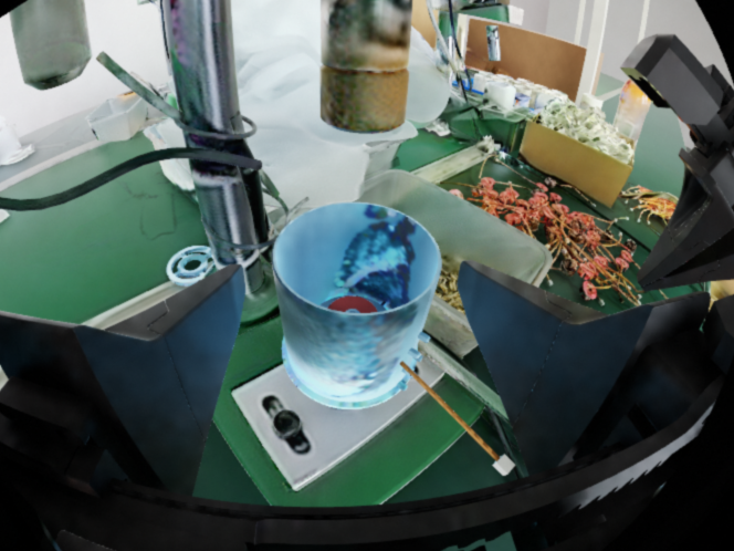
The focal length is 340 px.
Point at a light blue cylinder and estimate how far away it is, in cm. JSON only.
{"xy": [356, 241], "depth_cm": 13.1}
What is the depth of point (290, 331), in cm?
10.3
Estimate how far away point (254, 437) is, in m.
0.152
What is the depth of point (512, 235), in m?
0.251
